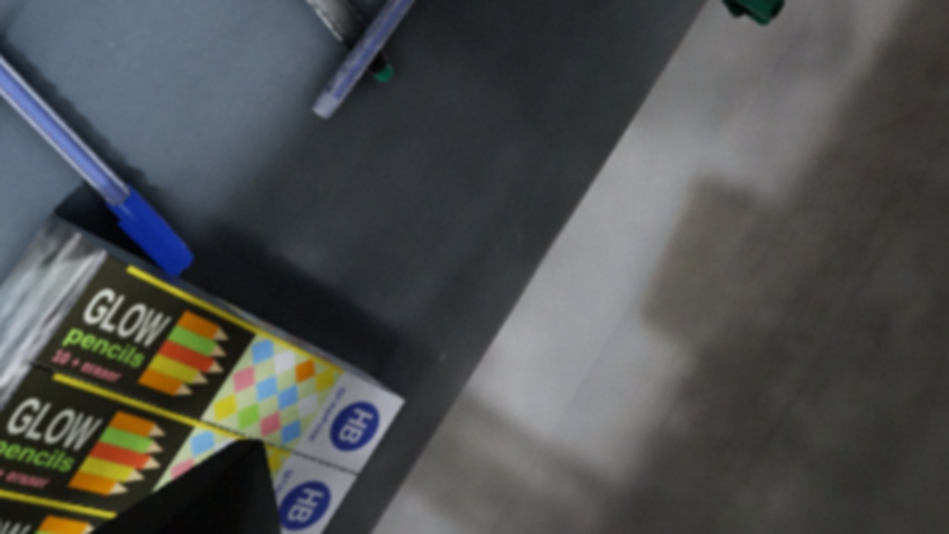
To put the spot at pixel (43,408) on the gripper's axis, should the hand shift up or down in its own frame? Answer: down
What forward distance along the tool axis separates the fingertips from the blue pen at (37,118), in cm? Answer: 22.4
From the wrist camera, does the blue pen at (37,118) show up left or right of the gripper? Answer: left
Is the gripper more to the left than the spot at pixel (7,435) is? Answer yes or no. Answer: no
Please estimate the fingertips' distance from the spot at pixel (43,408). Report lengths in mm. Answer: 308
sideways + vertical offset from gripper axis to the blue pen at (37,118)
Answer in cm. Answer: left: 18.4 / down: 5.3
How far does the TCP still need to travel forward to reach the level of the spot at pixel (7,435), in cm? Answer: 18.3
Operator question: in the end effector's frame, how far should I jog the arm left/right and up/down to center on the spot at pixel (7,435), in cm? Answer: left: 19.8 / down: 15.0
